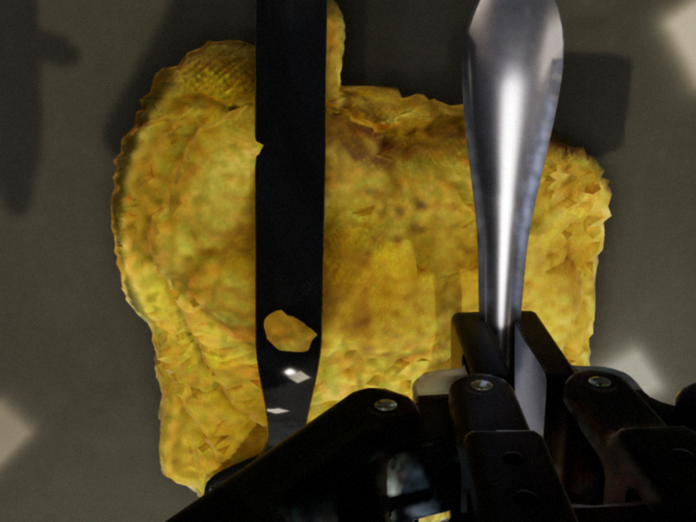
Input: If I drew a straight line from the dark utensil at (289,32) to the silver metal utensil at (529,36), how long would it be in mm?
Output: 76
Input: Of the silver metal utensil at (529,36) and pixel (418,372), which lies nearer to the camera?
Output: silver metal utensil at (529,36)
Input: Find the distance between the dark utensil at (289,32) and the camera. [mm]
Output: 190
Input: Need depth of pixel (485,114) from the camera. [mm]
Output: 145
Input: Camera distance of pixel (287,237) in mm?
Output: 201
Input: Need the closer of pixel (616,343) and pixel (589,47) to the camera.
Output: pixel (589,47)
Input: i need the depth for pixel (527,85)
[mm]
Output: 142
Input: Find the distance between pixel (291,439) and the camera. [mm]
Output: 110
